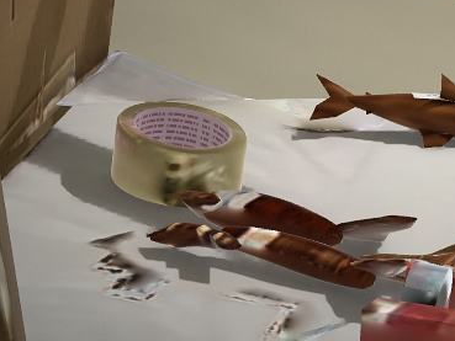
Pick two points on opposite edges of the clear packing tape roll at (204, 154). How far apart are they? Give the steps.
Real size ≈ 10.5 cm
Edge pixels: (113, 146), (243, 162)
Size in pixels = √((243 - 113)² + (162 - 146)²) = 131 px
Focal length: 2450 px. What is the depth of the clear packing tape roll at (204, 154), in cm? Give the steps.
Depth = focal length × real size / size in pixels = 2450 × 10.5 / 131 = 196.4 cm
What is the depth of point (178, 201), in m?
1.948
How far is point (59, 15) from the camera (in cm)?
210.1
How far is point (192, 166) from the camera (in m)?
1.940
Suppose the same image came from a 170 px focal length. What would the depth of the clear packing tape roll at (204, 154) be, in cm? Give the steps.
Depth = focal length × real size / size in pixels = 170 × 10.5 / 131 = 13.6 cm
